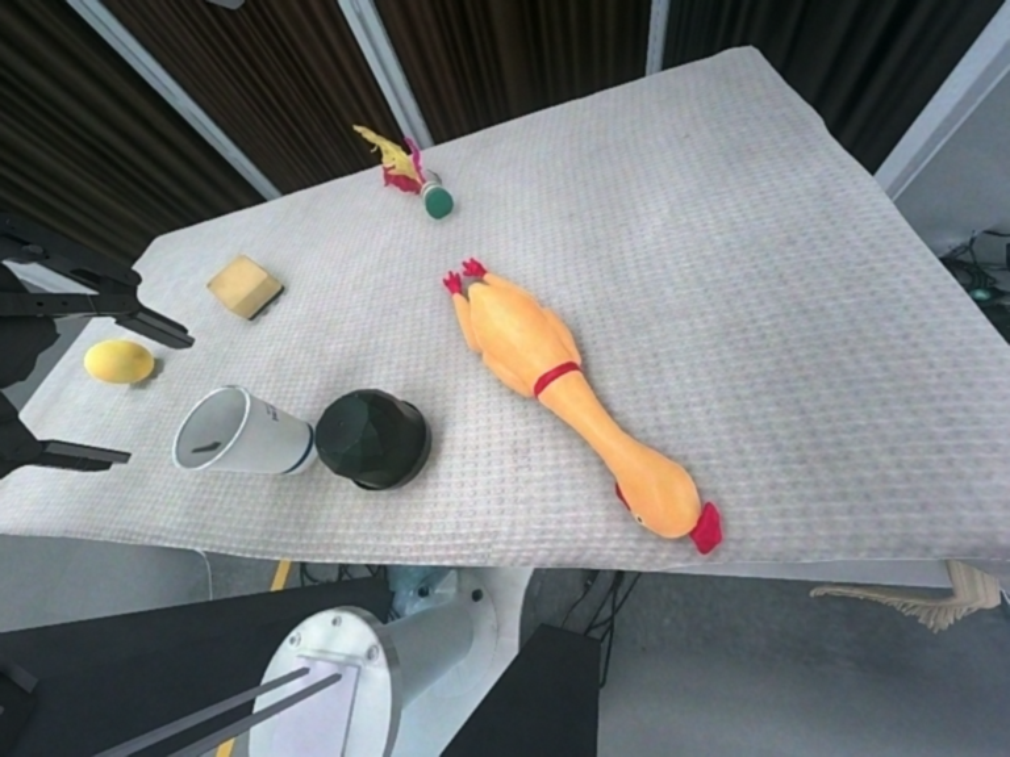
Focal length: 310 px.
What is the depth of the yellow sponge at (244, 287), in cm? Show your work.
True size ≈ 7.3 cm
Edge pixels: (225, 306), (264, 269)
Size in the image = sqrt((264 - 225)^2 + (306 - 269)^2) = 54 px
Distance = focal length * true size / size in the image = 310 * 7.3 / 54 = 41.9 cm
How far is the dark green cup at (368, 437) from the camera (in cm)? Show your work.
True size ≈ 8.2 cm
Edge pixels: (322, 414), (416, 461)
Size in the image = sqrt((416 - 322)^2 + (461 - 414)^2) = 105 px
Distance = focal length * true size / size in the image = 310 * 8.2 / 105 = 24.2 cm
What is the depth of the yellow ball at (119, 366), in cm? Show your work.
True size ≈ 6.0 cm
Edge pixels: (119, 340), (119, 383)
Size in the image = 383 - 340 = 43 px
Distance = focal length * true size / size in the image = 310 * 6.0 / 43 = 43.3 cm
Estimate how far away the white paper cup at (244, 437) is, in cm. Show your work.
True size ≈ 7.0 cm
Edge pixels: (244, 471), (246, 389)
Size in the image = sqrt((246 - 244)^2 + (471 - 389)^2) = 82 px
Distance = focal length * true size / size in the image = 310 * 7.0 / 82 = 26.5 cm
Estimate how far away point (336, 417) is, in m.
0.238
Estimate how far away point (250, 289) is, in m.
0.440
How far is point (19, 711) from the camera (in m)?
0.277
